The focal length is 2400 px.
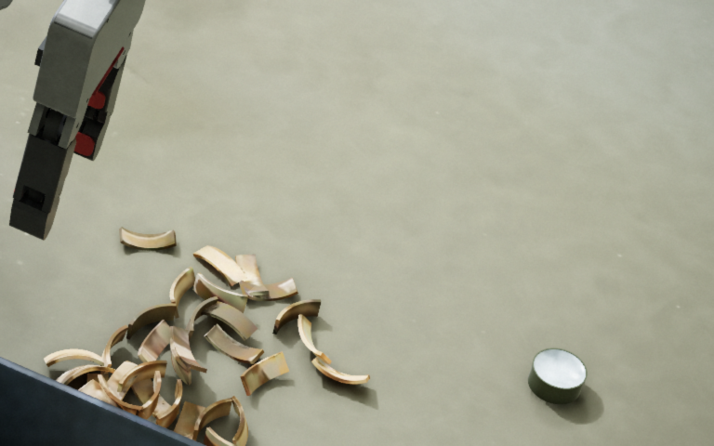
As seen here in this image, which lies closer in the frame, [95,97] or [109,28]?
[109,28]

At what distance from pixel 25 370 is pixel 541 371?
58.6 centimetres

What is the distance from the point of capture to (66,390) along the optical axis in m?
2.376

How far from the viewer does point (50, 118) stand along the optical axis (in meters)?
2.306

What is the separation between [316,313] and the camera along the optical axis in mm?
2658

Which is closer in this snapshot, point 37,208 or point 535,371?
point 37,208

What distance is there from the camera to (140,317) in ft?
8.468

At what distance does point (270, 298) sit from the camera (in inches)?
104.90

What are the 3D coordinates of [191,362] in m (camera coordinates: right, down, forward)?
(-0.175, 0.148, 2.545)

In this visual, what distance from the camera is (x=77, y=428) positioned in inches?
93.77

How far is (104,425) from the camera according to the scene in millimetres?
2372

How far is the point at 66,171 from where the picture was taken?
7.774 feet

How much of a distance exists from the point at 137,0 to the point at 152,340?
0.413 m

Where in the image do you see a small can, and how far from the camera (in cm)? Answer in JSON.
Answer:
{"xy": [553, 386], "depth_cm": 261.2}

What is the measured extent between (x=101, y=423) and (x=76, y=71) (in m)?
0.366

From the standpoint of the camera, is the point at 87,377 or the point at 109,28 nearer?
the point at 109,28

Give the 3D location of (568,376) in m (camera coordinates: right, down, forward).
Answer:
(0.232, 0.169, 2.633)

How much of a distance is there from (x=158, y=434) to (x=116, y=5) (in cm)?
42.9
